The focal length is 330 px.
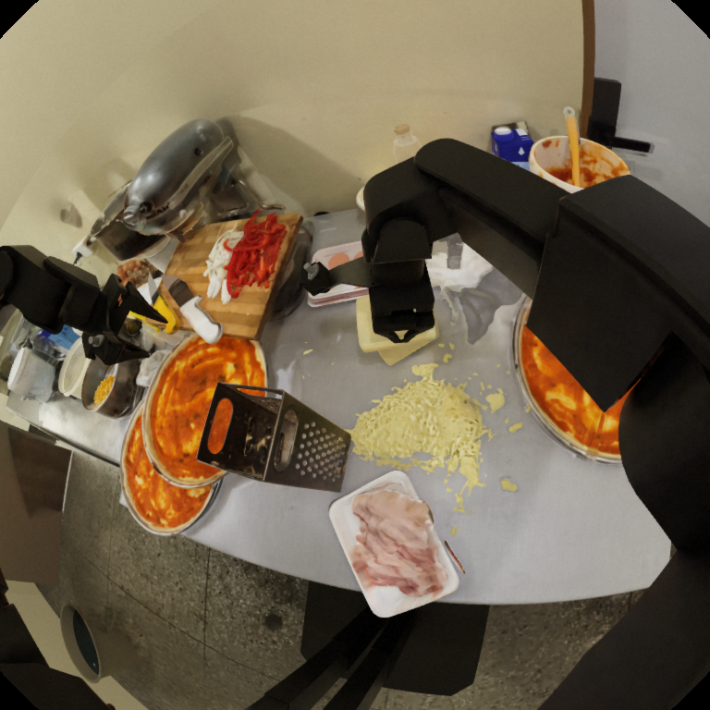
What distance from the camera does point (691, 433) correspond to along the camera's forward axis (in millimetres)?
82

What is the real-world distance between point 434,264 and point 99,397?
2.806ft

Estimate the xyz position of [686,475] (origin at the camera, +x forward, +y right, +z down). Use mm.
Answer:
(86, 149, 54)

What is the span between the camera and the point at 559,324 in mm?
156

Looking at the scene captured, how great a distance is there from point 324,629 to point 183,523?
73.4cm

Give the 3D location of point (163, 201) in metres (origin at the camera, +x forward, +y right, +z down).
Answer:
(0.415, -0.301, -0.240)

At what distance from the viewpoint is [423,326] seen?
34.5 centimetres

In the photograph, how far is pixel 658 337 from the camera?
93mm

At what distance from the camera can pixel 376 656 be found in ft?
1.576

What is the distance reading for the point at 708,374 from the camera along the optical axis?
0.241 feet

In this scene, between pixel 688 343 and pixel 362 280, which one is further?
pixel 362 280

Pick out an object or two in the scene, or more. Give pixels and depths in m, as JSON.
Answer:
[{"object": "metal box grater", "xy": [249, 438], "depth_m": 0.413}, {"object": "grey stand mixer", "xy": [192, 177], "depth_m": 0.445}]

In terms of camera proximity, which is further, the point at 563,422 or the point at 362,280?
the point at 563,422

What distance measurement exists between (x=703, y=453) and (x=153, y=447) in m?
0.771

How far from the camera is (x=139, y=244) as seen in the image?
589 mm

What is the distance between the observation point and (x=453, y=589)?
0.338m

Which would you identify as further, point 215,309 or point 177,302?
point 177,302

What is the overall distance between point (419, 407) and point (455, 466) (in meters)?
0.102
